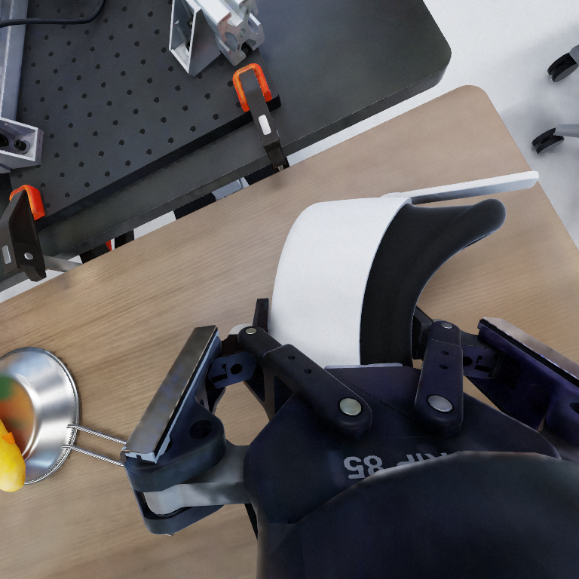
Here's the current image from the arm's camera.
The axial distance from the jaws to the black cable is 0.224 metres.
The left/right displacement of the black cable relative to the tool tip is 0.245 metres to the left.
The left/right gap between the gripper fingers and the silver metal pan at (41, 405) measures 0.259 metres to the left.
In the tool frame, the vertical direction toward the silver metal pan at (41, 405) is down.
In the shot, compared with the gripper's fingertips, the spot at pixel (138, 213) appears higher.
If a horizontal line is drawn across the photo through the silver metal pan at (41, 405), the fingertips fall above it.
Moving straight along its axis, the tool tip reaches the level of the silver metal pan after 0.048 metres.
